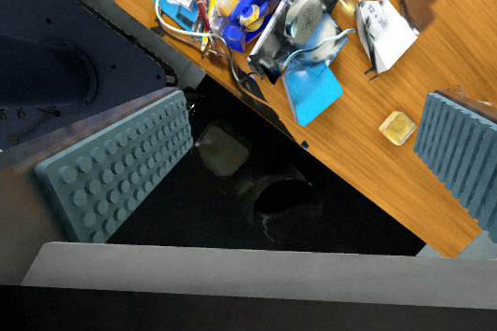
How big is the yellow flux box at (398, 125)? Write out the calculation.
Physical span ≈ 5.9 cm
Edges: (387, 138), (407, 116)
Span in pixels = √((407 − 387)² + (138 − 116)²) = 30 px
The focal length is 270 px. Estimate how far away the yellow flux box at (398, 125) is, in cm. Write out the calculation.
Distance from the camera = focal length × physical span ÷ span in pixels = 270 × 5.9 ÷ 30 = 53.1 cm
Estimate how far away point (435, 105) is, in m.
0.087
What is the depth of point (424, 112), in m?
0.093
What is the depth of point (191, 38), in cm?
47.4
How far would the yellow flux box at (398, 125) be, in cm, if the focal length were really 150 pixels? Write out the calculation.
Distance from the camera = focal length × physical span ÷ span in pixels = 150 × 5.9 ÷ 30 = 29.5 cm
